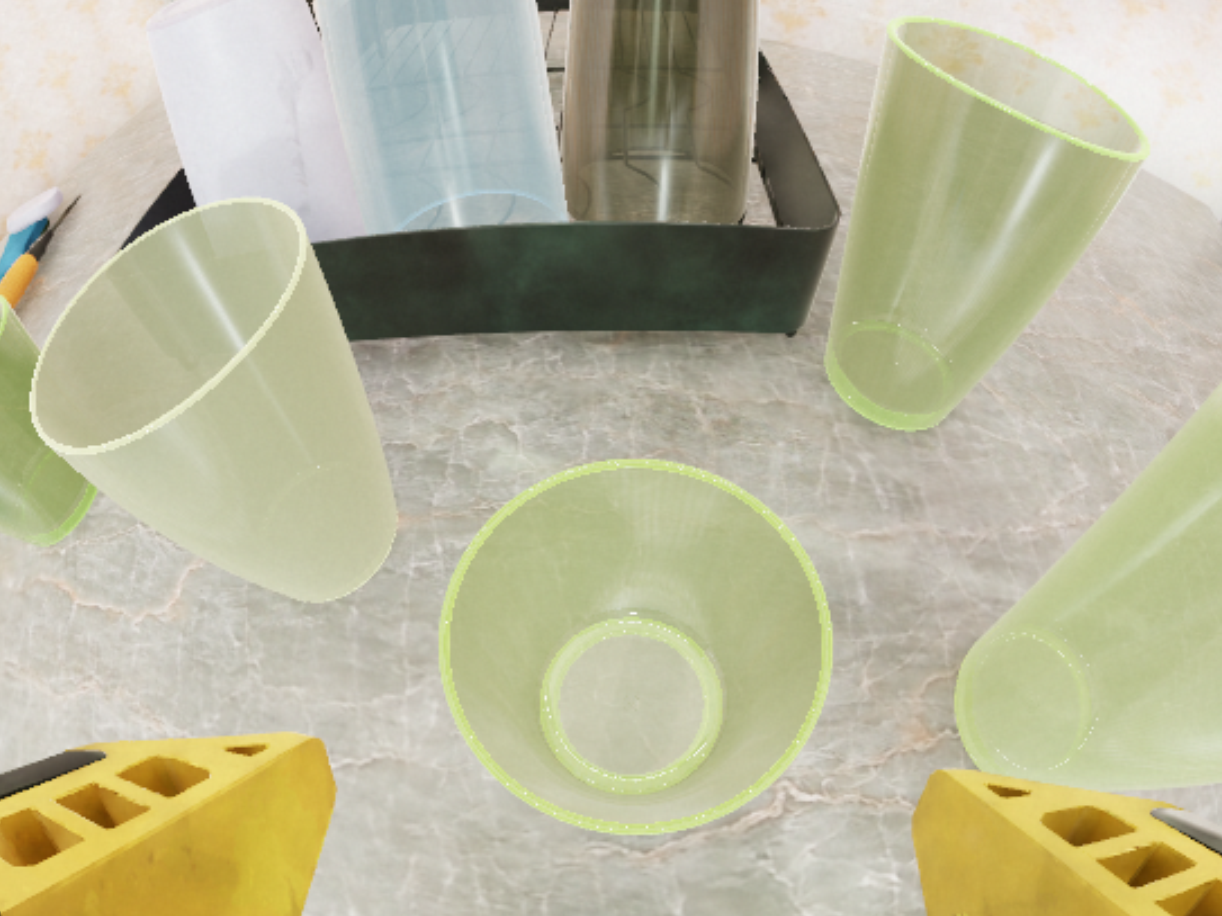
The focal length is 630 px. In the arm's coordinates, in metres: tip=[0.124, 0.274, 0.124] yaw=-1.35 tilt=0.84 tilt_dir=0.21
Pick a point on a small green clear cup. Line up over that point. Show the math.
Small green clear cup: pixel (624, 651)
Spot straight below the gripper: (620, 806)
Gap right in the image: about -0.001 m
Gap up in the image: about 0.046 m
Image right, in the arm's axes = (cos(yaw), sin(yaw)) = (cos(-1.35), sin(-1.35)) = (0.219, -0.976)
Image up, in the arm's axes = (-sin(yaw), cos(yaw)) = (0.976, 0.219)
Move = gap right * image right + gap up * image up = -0.001 * (0.219, -0.976) + 0.046 * (0.976, 0.219) = (0.045, 0.011) m
Goal = tip + move = (0.124, 0.274) + (0.045, 0.011) = (0.169, 0.285) m
Distance to move = sqrt(0.045^2 + 0.011^2) = 0.046 m
Lined up before the move (within 0.02 m)? 0.046 >= 0.02, so no
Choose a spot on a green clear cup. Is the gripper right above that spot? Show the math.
Green clear cup: pixel (1036, 138)
Spot straight below the gripper: (620, 806)
Gap right in the image: about 0.090 m
Gap up in the image: about 0.128 m
Image right, in the arm's axes = (cos(yaw), sin(yaw)) = (cos(-1.35), sin(-1.35)) = (0.219, -0.976)
Image up, in the arm's axes = (-sin(yaw), cos(yaw)) = (0.976, 0.219)
Move = gap right * image right + gap up * image up = 0.090 * (0.219, -0.976) + 0.128 * (0.976, 0.219) = (0.145, -0.060) m
Goal = tip + move = (0.124, 0.274) + (0.145, -0.060) = (0.269, 0.214) m
Distance to move = sqrt(0.145^2 + (-0.060)^2) = 0.157 m
Lined up (within 0.02 m)? 0.157 >= 0.02, so no
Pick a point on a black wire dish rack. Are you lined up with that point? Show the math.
Black wire dish rack: pixel (669, 255)
Spot straight below the gripper: (620, 806)
Gap right in the image: about 0.007 m
Gap up in the image: about 0.159 m
Image right, in the arm's axes = (cos(yaw), sin(yaw)) = (cos(-1.35), sin(-1.35)) = (0.219, -0.976)
Image up, in the arm's axes = (-sin(yaw), cos(yaw)) = (0.976, 0.219)
Move = gap right * image right + gap up * image up = 0.007 * (0.219, -0.976) + 0.159 * (0.976, 0.219) = (0.157, 0.028) m
Goal = tip + move = (0.124, 0.274) + (0.157, 0.028) = (0.281, 0.302) m
Distance to move = sqrt(0.157^2 + 0.028^2) = 0.159 m
Lined up (within 0.02 m)? 0.159 >= 0.02, so no
